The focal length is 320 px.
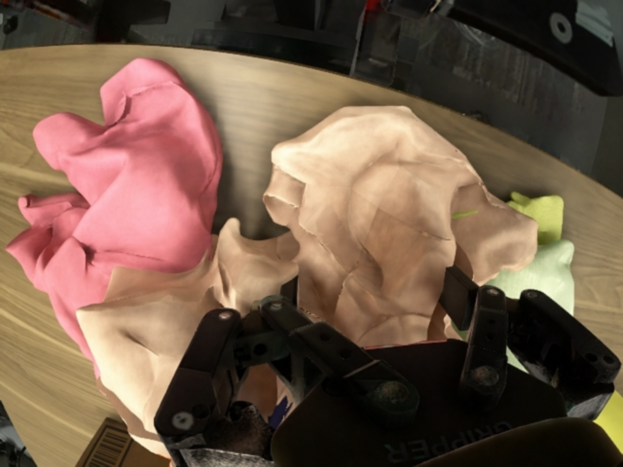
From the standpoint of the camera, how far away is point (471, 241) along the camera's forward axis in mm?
177

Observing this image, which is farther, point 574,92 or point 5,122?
point 574,92

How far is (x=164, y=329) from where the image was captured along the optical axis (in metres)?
0.110

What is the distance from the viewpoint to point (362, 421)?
66 mm

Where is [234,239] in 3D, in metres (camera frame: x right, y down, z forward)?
(-0.039, 0.003, 0.158)

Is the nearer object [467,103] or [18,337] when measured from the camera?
[18,337]

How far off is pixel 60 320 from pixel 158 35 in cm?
94.5

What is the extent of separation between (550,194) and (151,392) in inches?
11.26

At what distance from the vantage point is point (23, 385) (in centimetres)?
27.1

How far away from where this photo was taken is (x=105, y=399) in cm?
26.3

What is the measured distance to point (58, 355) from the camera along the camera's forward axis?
24.9 centimetres

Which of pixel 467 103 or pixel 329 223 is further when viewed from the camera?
pixel 467 103

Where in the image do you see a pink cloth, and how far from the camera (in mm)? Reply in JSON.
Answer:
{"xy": [170, 207], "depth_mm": 145}

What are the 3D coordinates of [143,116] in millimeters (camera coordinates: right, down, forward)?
(-95, -67, 156)

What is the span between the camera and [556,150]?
33.15 inches

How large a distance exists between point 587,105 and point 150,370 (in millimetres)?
1369

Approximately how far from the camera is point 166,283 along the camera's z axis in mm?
138

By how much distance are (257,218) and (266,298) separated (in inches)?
3.88
